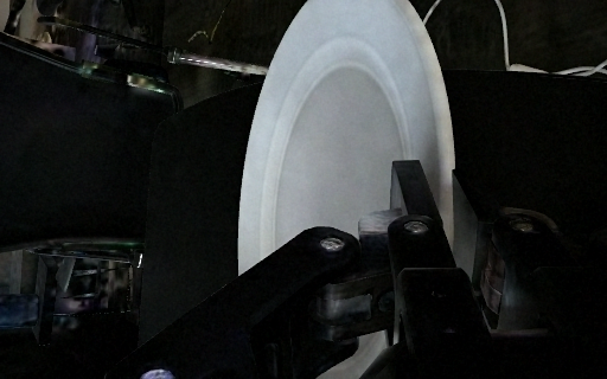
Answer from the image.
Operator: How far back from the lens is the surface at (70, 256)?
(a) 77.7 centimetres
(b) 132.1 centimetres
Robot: (b) 132.1 centimetres
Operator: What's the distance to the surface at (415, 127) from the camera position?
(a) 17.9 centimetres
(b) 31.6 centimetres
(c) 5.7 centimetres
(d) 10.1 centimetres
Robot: (a) 17.9 centimetres
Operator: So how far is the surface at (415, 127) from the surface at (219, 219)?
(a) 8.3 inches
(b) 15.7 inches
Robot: (a) 8.3 inches
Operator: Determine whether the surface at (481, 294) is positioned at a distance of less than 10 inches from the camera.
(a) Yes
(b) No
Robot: (a) Yes
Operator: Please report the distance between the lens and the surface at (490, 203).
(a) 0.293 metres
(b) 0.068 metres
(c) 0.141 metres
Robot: (c) 0.141 metres
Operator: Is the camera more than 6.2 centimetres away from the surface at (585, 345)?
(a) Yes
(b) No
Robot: (a) Yes
